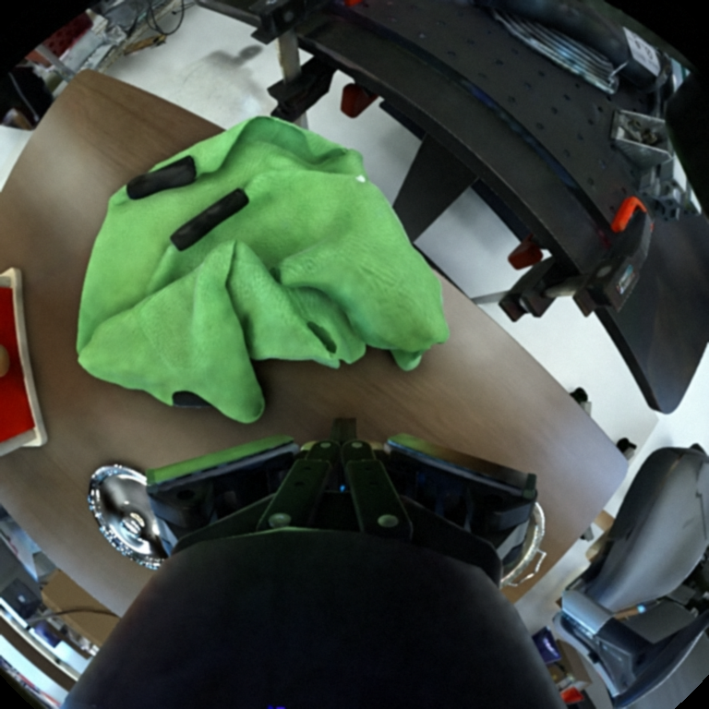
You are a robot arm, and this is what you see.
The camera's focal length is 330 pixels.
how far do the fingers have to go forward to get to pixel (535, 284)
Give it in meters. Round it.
0.05
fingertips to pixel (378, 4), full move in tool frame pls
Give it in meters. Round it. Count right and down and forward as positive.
(0.02, -0.30, 0.01)
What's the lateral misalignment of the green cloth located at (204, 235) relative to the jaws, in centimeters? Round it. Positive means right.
-8
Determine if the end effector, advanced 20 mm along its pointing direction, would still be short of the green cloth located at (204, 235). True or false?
false
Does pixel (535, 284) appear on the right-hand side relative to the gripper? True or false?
true
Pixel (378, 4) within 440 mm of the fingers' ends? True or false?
true
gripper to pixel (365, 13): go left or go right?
right
